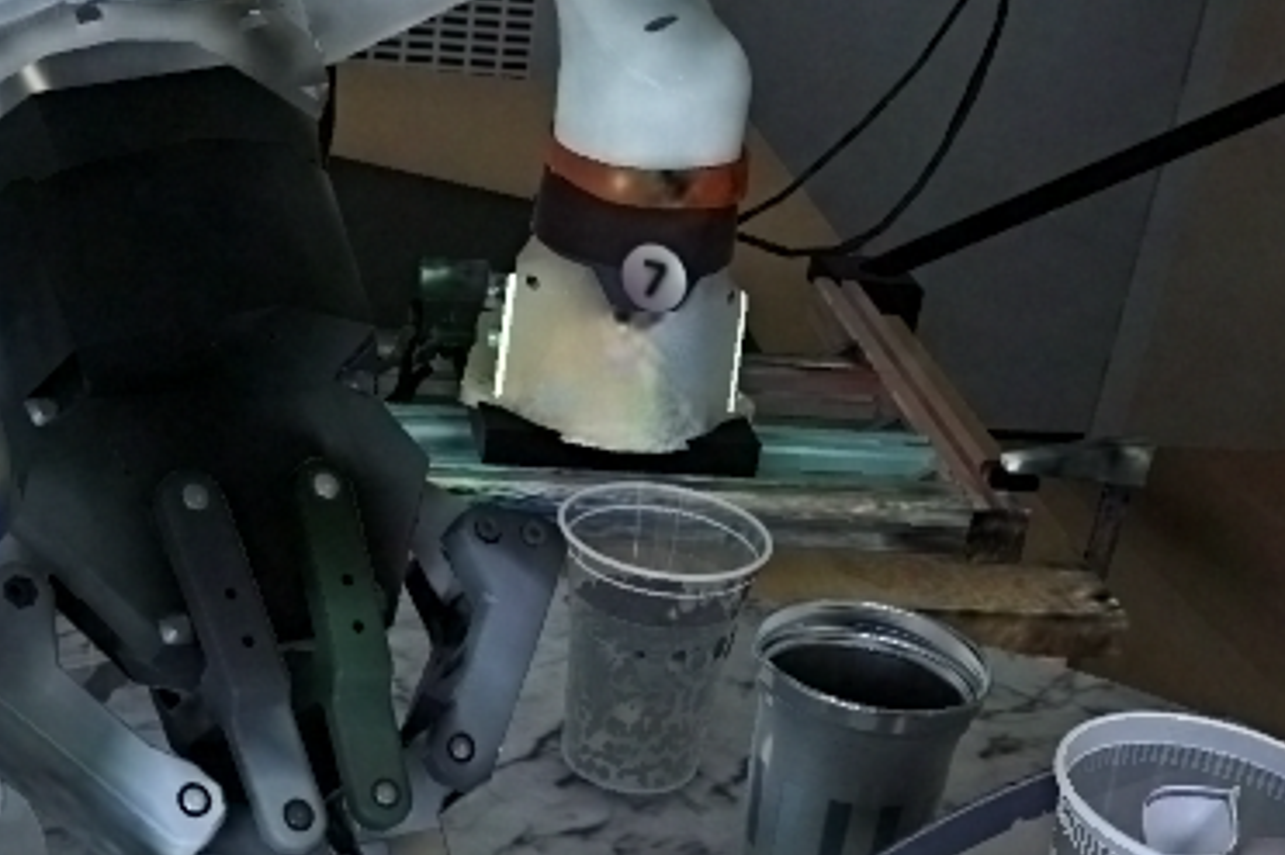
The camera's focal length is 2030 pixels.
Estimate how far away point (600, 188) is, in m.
1.15
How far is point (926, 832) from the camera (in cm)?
72.0
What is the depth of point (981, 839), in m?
0.75
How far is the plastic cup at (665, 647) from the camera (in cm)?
94.2
